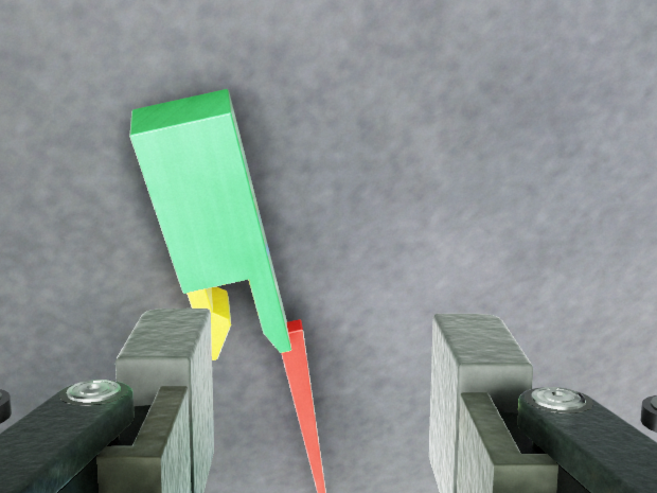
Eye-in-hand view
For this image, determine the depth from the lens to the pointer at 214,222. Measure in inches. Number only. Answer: 4.8
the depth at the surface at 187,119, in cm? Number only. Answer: 11.3
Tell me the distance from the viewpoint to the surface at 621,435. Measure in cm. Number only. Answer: 6.8
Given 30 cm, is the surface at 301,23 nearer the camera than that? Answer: Yes
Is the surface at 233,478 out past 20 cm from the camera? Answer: No
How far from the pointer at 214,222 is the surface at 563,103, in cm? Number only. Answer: 5.6
